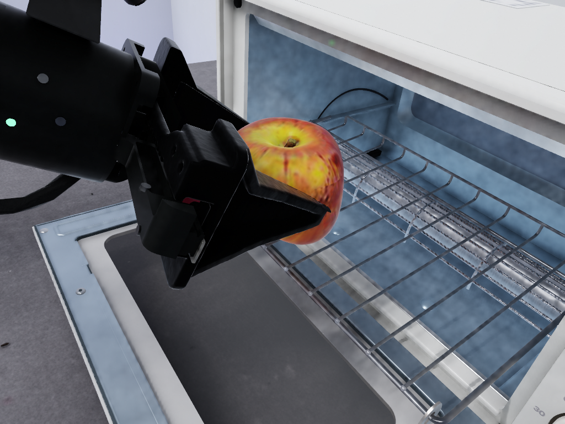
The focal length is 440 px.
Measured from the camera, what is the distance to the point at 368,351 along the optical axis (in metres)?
0.213

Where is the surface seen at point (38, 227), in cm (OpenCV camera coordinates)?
(-17.8, 1.2, 32.2)

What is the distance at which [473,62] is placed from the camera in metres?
0.185

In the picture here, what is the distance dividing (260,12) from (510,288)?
25.4cm

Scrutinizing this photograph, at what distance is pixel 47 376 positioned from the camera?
27.5 centimetres

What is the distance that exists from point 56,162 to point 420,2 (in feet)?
0.813

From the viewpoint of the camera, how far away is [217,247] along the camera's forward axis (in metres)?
0.183

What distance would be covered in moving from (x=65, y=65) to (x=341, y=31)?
13.6cm

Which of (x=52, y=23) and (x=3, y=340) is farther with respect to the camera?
(x=3, y=340)

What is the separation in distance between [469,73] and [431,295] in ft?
0.627

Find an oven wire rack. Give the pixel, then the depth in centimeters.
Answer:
(388, 374), 20.5 centimeters

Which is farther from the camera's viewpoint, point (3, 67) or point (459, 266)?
point (459, 266)

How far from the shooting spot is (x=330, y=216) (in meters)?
0.227

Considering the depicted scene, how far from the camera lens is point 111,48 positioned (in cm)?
17.6

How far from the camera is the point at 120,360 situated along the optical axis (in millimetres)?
238

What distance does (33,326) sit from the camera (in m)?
0.305

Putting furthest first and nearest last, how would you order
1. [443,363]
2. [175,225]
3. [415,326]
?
[415,326]
[443,363]
[175,225]

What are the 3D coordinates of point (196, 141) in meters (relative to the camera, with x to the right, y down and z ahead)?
(-0.028, -0.023, 0.145)
